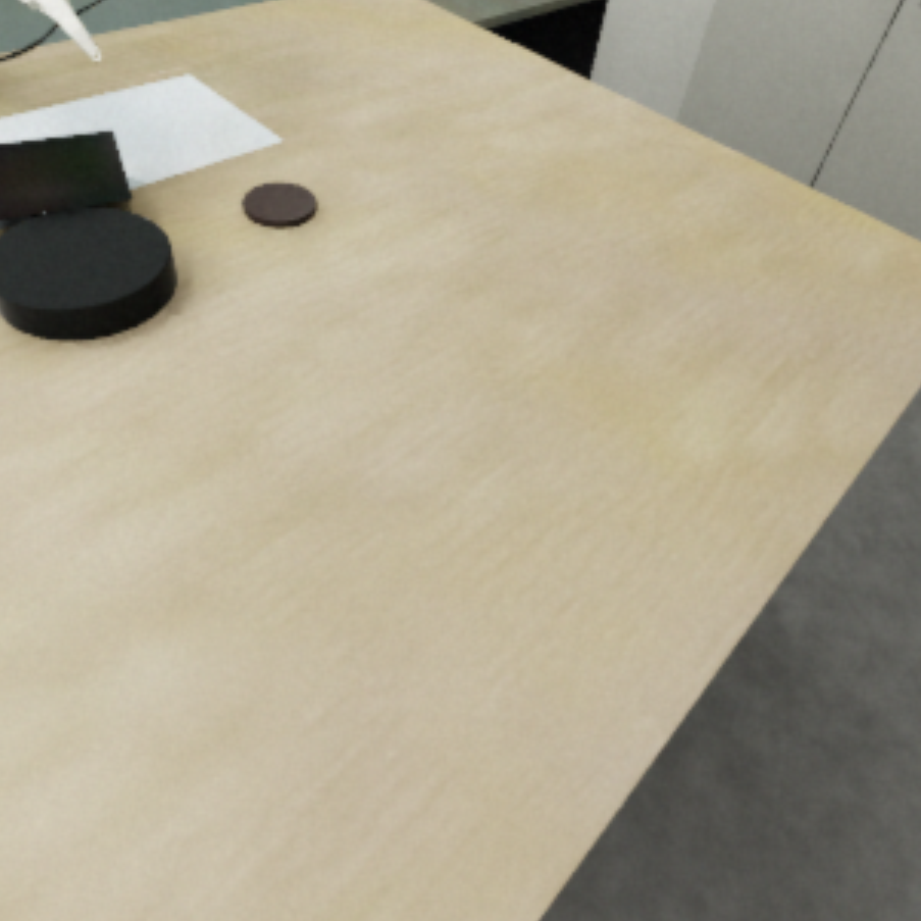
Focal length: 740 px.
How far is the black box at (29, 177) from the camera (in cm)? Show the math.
Real size ≈ 6.3 cm
Opposite edges: (25, 140), (33, 213)
Size in the image = √((33 − 25)² + (213 − 140)²) = 73 px
Distance from the camera = focal length × real size ÷ size in the image = 740 × 6.3 ÷ 73 = 63.9 cm
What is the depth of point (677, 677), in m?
0.485
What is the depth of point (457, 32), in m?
1.209
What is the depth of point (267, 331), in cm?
66.2
